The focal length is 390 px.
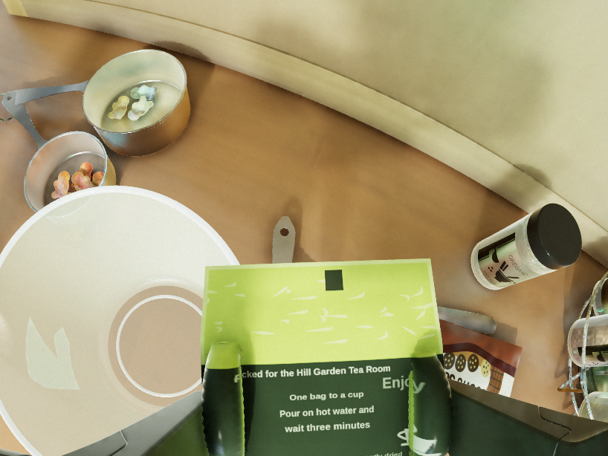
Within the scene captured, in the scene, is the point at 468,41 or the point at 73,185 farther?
the point at 73,185

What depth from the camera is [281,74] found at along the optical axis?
0.315 metres

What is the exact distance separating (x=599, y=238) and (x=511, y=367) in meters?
0.160

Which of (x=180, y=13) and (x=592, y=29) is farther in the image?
(x=180, y=13)

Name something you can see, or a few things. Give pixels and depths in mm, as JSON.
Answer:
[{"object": "small spice jar", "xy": [509, 257], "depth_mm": 250}, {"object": "wire spice rack", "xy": [605, 379], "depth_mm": 278}, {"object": "green packet", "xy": [369, 389], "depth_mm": 98}]

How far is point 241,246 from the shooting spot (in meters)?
0.282

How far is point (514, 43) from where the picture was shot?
0.204 m

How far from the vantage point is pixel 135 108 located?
0.298 metres

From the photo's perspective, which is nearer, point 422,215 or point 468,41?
point 468,41

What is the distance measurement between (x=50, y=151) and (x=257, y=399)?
277 millimetres

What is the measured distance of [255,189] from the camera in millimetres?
298

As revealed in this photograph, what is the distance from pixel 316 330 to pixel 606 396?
308 millimetres

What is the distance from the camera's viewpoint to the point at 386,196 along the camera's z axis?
1.020ft

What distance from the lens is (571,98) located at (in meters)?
0.212

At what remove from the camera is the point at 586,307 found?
30.7 centimetres

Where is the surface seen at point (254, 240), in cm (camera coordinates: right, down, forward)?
(-3.6, 0.9, 28.5)

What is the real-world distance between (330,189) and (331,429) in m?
0.227

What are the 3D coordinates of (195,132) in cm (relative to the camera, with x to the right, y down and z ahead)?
(-8.7, -8.0, 30.9)
